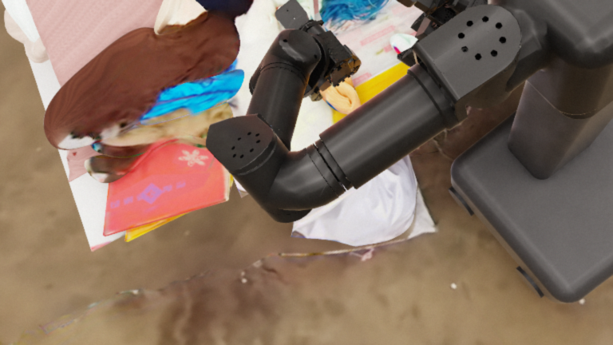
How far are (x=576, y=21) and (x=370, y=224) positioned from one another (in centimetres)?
116.0

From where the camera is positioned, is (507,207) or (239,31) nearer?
(239,31)

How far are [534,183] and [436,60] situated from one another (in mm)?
982

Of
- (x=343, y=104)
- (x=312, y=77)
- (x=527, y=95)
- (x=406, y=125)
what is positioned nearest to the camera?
(x=406, y=125)

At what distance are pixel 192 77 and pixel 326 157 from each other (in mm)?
702

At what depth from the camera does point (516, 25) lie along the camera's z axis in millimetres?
747

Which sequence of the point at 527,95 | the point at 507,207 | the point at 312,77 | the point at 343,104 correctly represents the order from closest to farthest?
the point at 312,77
the point at 527,95
the point at 343,104
the point at 507,207

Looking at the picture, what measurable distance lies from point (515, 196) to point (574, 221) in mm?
148

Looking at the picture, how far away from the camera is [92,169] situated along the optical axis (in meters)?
1.455

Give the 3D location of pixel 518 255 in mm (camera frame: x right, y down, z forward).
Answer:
(526, 205, 1648)

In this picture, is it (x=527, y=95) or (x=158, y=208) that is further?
(x=158, y=208)

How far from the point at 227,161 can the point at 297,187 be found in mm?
96

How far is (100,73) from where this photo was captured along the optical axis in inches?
54.90

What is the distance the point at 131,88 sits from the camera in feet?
4.625

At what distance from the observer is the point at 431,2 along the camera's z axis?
117.1 centimetres

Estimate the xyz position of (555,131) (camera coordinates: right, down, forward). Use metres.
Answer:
(0.468, -0.077, 1.250)

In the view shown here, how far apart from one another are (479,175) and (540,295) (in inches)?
14.38

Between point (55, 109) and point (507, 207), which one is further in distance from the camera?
point (507, 207)

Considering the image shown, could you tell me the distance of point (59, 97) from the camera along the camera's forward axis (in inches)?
55.57

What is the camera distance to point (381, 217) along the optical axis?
72.32 inches

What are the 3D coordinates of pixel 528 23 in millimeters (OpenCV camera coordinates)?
(259, -173, 773)

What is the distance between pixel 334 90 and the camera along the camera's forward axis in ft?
4.540

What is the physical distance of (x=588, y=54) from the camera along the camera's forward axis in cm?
74.2
